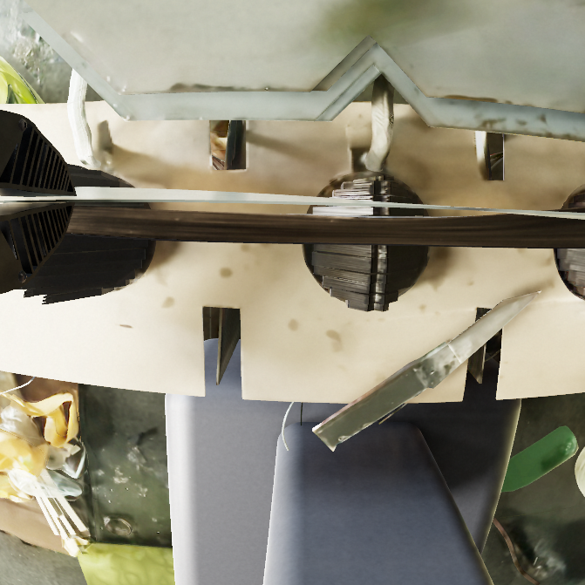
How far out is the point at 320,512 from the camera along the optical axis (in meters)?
0.393

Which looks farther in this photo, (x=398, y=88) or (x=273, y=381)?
(x=273, y=381)

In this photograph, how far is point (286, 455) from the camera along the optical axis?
502mm

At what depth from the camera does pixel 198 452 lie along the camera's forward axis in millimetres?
580

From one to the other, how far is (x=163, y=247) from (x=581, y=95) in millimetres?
312

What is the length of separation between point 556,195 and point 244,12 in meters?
0.267

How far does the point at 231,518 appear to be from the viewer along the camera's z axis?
1.969ft

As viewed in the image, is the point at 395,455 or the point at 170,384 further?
the point at 395,455

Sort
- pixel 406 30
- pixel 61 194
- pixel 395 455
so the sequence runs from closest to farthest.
1. pixel 61 194
2. pixel 406 30
3. pixel 395 455

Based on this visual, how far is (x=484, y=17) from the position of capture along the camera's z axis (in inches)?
9.99

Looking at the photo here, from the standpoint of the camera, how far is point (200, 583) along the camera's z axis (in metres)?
0.627

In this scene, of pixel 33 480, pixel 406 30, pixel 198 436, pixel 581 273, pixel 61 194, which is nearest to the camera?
pixel 61 194

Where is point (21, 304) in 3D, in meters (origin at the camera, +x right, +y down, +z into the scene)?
(-0.217, 0.014, 0.347)

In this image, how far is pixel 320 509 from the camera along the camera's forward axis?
397 millimetres

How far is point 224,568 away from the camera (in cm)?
62.0

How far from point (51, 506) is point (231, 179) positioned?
35.55 inches

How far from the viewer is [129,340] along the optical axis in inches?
13.80

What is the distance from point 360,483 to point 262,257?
0.811 feet

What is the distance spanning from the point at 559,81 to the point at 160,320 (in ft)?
1.069

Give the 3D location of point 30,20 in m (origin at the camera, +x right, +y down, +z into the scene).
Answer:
(-0.179, -0.187, 0.262)

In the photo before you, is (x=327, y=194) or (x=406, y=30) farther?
(x=327, y=194)

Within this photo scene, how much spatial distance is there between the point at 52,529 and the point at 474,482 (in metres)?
0.881

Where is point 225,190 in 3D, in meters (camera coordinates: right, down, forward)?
(-0.047, -0.071, 0.330)
